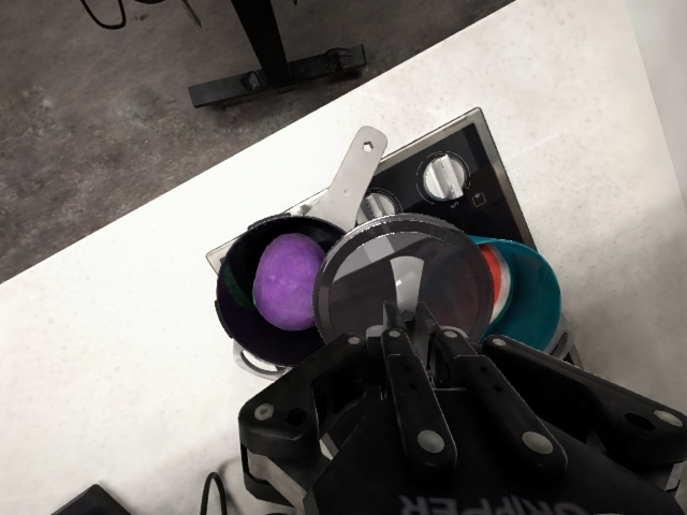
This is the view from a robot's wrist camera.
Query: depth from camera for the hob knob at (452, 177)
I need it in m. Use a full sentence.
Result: The camera is separated from the hob knob at (452, 177) by 0.255 metres.
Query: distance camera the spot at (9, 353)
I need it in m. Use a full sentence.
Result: The spot at (9, 353) sits 0.284 metres from the camera.
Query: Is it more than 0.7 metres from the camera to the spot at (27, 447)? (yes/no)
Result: no
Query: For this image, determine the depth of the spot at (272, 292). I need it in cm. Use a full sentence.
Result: From the viewpoint of this photo, the spot at (272, 292) is 22.3 centimetres away.
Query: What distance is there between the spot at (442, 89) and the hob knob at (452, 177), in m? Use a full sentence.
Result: As the crow flies, the spot at (442, 89) to the hob knob at (452, 177) is 0.087 metres.
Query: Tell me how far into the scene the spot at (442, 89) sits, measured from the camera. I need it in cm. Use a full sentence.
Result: From the viewpoint of this photo, the spot at (442, 89) is 26.6 centimetres away.
